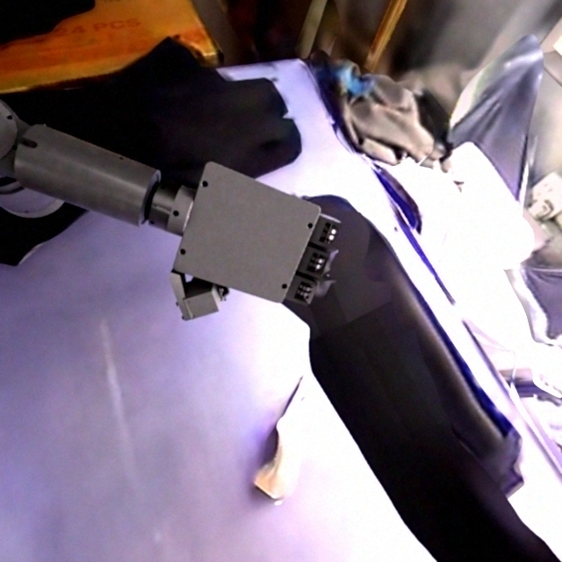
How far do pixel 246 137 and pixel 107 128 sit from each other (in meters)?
0.258

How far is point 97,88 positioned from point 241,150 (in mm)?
297

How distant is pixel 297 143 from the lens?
74.1 centimetres

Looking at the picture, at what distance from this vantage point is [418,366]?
0.429 meters

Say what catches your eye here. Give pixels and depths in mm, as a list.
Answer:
- narrow blue strip [389,190]: 700 mm

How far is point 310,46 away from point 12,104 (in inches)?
30.19

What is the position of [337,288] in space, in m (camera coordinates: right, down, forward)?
(0.075, 0.010, 0.431)

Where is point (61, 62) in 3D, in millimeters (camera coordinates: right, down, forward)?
(-509, -505, 759)

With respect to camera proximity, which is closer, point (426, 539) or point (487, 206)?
point (426, 539)

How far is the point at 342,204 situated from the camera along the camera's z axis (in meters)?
0.683

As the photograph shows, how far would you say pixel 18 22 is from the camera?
0.745 metres

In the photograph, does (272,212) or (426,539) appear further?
(426,539)

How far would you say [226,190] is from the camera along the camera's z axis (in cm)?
26.5

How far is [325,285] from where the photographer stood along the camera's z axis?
33.8 cm

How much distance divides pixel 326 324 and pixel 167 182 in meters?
0.264

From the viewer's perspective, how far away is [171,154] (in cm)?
62.6

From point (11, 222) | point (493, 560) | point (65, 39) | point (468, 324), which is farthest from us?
point (65, 39)

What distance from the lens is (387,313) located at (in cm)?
44.8
